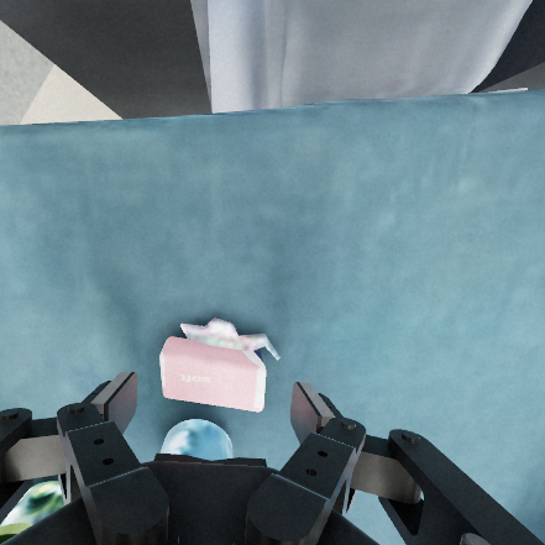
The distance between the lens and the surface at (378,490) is 4 inches.
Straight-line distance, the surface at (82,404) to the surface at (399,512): 4 inches.
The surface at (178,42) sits 11 inches from the camera.
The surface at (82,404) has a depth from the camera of 3 inches.
